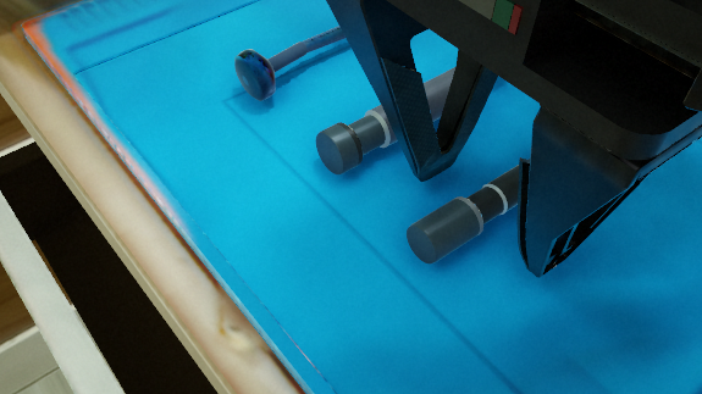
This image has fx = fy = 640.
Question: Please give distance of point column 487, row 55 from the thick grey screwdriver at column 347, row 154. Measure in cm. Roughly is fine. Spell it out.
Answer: Nine centimetres.

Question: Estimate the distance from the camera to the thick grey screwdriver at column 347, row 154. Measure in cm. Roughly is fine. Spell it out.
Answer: Twenty centimetres.

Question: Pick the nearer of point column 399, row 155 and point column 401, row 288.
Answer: Point column 401, row 288.

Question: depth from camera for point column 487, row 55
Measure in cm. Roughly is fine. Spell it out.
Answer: Twelve centimetres.

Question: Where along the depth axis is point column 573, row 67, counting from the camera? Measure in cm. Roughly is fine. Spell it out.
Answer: Eleven centimetres.

